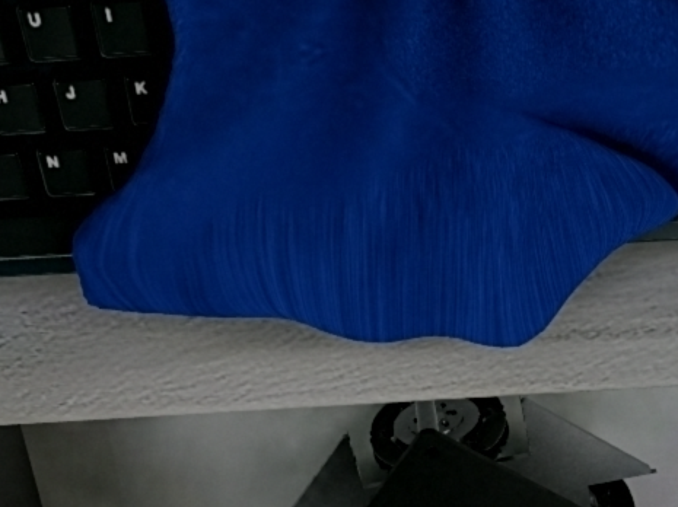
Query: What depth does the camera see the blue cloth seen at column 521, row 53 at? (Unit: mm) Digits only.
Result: 199
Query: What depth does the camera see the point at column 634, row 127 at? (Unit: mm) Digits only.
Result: 215
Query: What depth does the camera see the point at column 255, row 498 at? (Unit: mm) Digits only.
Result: 1183
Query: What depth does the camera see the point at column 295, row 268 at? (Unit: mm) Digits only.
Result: 233
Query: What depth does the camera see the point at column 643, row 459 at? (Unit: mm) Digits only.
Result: 1143
